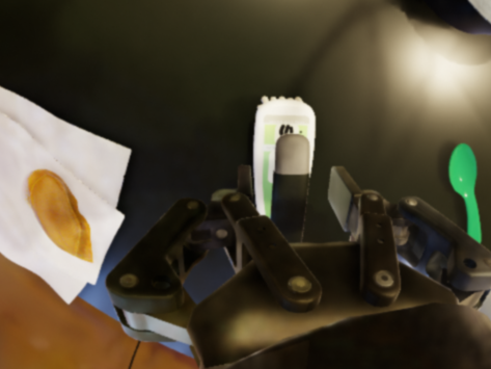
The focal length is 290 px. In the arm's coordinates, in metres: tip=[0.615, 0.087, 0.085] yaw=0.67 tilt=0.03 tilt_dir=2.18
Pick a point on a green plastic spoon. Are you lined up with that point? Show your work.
Green plastic spoon: at (460, 164)
Going straight down, the gripper lands at: (286, 168)
Error right in the picture ≈ 0.173 m
Error up in the picture ≈ -0.007 m
Picture right, in the arm's axes = (cos(yaw), sin(yaw)) = (cos(0.67), sin(0.67)) = (0.784, 0.621)
Picture up, in the arm's axes = (-sin(yaw), cos(yaw)) = (-0.621, 0.784)
Move = error right × picture right + error up × picture up = 0.173 × (0.784, 0.621) + (-0.007) × (-0.621, 0.784) = (0.140, 0.102) m
Goal = tip + move = (0.615, 0.087) + (0.140, 0.102) = (0.755, 0.189) m
Length of the move = √(0.140² + 0.102²) = 0.173 m
Lined up (within 0.02 m)? 0.173 ≥ 0.02, so no
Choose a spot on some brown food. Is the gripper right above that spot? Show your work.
Brown food: at (69, 235)
Going straight down, the gripper lands at: (286, 168)
Error right in the picture ≈ -0.189 m
Error up in the picture ≈ -0.084 m
Picture right, in the arm's axes = (cos(yaw), sin(yaw)) = (cos(0.67), sin(0.67)) = (0.784, 0.621)
Picture up, in the arm's axes = (-sin(yaw), cos(yaw)) = (-0.621, 0.784)
Move = error right × picture right + error up × picture up = -0.189 × (0.784, 0.621) + (-0.084) × (-0.621, 0.784) = (-0.096, -0.183) m
Goal = tip + move = (0.615, 0.087) + (-0.096, -0.183) = (0.519, -0.096) m
Length of the move = √((-0.096)² + (-0.183)²) = 0.207 m
Lined up (within 0.02 m)? 0.207 ≥ 0.02, so no
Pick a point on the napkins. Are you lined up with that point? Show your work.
Napkins: at (77, 154)
Going straight down, the gripper lands at: (286, 168)
Error right in the picture ≈ -0.165 m
Error up in the picture ≈ -0.005 m, after correcting for the viewing angle (in raw pixels, the point is above the landing spot)
Picture right, in the arm's axes = (cos(yaw), sin(yaw)) = (cos(0.67), sin(0.67)) = (0.784, 0.621)
Picture up, in the arm's axes = (-sin(yaw), cos(yaw)) = (-0.621, 0.784)
Move = error right × picture right + error up × picture up = -0.165 × (0.784, 0.621) + (-0.005) × (-0.621, 0.784) = (-0.126, -0.106) m
Goal = tip + move = (0.615, 0.087) + (-0.126, -0.106) = (0.489, -0.019) m
Length of the move = √((-0.126)² + (-0.106)²) = 0.165 m
Lined up (within 0.02 m)? 0.165 ≥ 0.02, so no
